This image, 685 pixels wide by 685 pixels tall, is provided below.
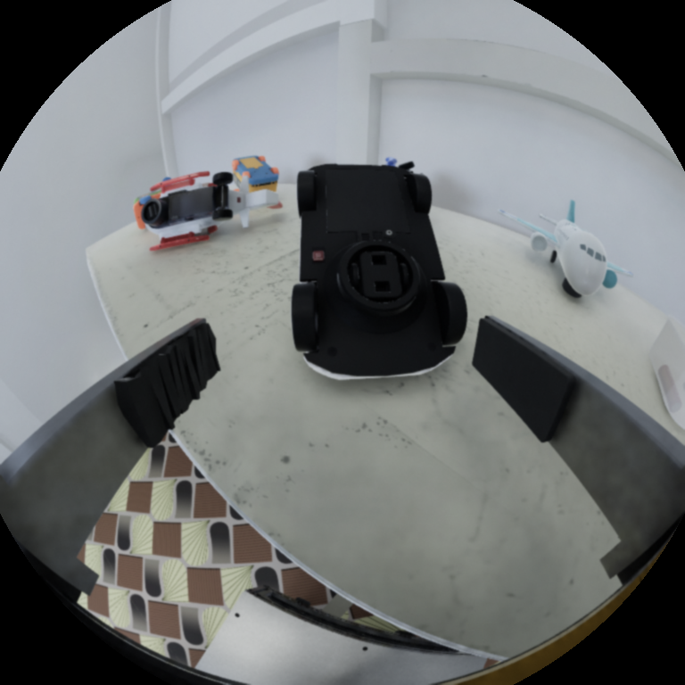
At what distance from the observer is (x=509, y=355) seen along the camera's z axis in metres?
0.068

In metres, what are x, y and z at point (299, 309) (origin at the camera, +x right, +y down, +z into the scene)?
(-0.017, -0.013, 0.103)

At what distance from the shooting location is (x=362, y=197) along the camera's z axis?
0.135 m

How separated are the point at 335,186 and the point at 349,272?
0.205ft

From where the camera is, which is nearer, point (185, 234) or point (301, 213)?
point (301, 213)

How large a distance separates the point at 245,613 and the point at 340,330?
571mm

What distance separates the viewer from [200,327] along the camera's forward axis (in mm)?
79

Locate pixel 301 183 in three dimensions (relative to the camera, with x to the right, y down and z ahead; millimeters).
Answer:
(-22, -86, 123)

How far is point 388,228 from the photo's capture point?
129mm

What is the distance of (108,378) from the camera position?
0.139 ft

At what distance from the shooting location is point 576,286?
17.4 cm

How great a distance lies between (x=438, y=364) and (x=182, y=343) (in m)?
0.102

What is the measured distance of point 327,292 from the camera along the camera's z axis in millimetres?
117

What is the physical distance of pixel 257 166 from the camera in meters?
0.401

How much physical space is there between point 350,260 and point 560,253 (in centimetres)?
26.2

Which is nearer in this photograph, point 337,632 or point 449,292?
point 449,292

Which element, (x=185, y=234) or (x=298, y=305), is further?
(x=185, y=234)
